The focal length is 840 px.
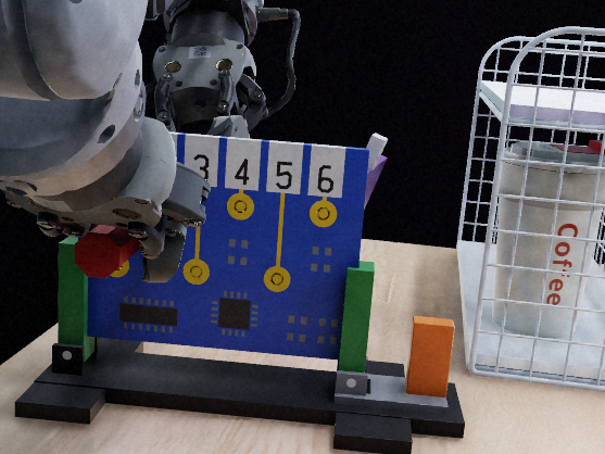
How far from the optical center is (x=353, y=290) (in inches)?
20.71

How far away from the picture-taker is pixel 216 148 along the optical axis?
0.52m

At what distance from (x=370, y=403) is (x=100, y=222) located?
0.736 feet

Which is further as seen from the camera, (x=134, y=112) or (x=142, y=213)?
(x=142, y=213)

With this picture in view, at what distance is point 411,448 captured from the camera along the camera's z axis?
492 millimetres

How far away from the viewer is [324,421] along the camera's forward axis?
52.5 centimetres

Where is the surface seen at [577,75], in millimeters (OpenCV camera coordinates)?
(187, -103, 572)

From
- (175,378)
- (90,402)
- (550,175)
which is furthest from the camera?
(550,175)

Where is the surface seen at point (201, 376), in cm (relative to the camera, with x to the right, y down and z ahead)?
(-6.7, 9.9, 55.9)

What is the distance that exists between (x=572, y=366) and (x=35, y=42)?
50.8 centimetres

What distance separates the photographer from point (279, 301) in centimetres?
54.0

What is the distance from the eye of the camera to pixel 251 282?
53.8cm

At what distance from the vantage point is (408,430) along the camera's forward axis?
50.4 centimetres

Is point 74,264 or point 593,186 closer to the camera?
point 74,264

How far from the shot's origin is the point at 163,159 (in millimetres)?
364

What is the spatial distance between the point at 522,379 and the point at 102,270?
34.9 cm

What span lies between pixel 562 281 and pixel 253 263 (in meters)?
0.27
